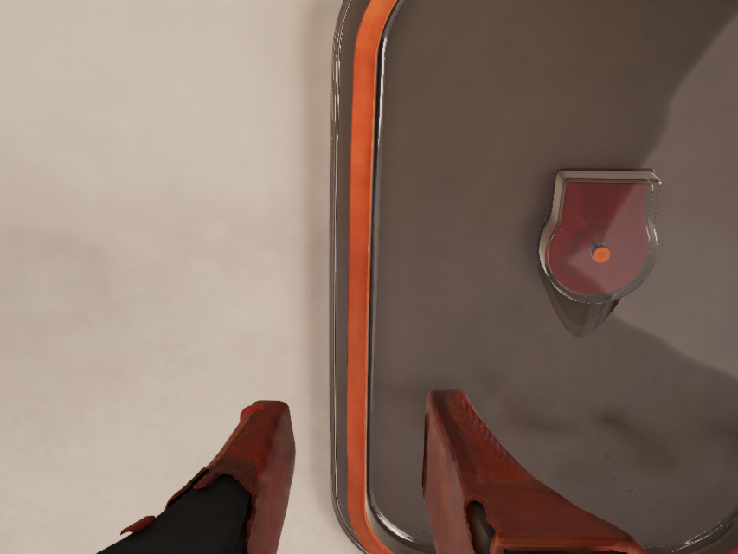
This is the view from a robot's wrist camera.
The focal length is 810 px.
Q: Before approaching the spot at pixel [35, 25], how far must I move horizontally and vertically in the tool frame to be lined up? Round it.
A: 9 centimetres left; 8 centimetres up
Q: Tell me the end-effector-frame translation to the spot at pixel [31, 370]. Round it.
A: 11 centimetres left; 3 centimetres down; 8 centimetres forward
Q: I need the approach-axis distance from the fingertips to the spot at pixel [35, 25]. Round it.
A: 8 centimetres
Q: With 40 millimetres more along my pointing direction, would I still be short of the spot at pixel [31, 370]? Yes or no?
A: Yes
